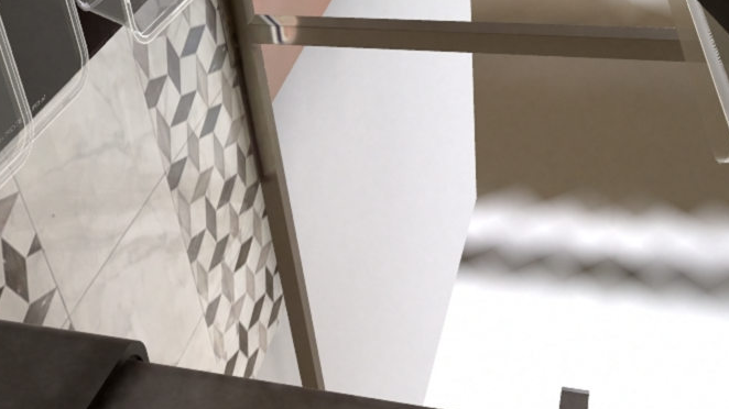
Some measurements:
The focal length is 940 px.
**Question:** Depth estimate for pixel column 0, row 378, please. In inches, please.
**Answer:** In this image, the depth of pixel column 0, row 378 is roughly 21.4 inches.

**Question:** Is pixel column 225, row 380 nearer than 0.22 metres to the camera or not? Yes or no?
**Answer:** no

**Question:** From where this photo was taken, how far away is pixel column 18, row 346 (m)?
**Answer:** From the viewpoint of this photo, pixel column 18, row 346 is 0.565 metres away.

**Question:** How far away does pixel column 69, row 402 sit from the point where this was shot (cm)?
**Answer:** In camera coordinates, pixel column 69, row 402 has a depth of 52.5 centimetres.

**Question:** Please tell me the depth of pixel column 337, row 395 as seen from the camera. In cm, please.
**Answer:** Pixel column 337, row 395 lies at roughly 53.1 centimetres from the camera.

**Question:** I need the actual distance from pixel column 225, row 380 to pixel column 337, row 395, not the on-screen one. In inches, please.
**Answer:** The segment joining pixel column 225, row 380 and pixel column 337, row 395 has a length of 2.6 inches.

